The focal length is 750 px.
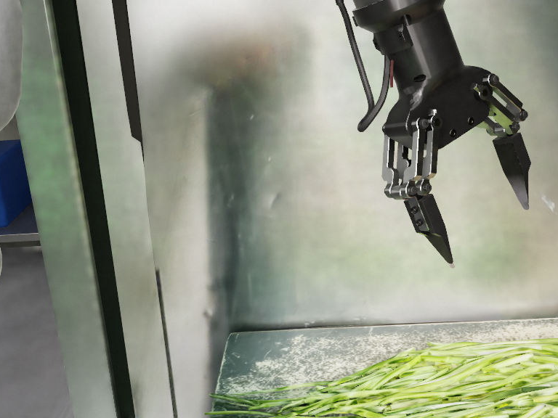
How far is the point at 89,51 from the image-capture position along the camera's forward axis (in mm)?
845

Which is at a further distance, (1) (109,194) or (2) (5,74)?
(1) (109,194)

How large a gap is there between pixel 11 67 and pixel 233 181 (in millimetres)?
345

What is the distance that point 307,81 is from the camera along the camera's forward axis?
2.776 ft

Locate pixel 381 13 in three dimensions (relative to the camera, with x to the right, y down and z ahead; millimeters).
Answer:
(68, -129, 489)

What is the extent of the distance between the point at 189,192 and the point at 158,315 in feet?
0.573

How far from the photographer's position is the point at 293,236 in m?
0.913

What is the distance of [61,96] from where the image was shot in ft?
2.832

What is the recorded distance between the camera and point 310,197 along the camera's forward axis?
895 mm

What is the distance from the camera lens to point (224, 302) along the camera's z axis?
0.950 m

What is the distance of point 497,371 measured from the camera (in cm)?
78.0

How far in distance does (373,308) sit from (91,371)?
0.382 m

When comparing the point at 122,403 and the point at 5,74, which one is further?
the point at 122,403

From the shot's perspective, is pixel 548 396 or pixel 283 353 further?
pixel 283 353

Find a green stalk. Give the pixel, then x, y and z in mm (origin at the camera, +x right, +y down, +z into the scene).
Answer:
[440,384], at (169, 184, 777)

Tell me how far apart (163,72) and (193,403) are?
442mm

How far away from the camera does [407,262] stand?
921 mm

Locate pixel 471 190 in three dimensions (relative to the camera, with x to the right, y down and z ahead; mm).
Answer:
(231, -22, 886)
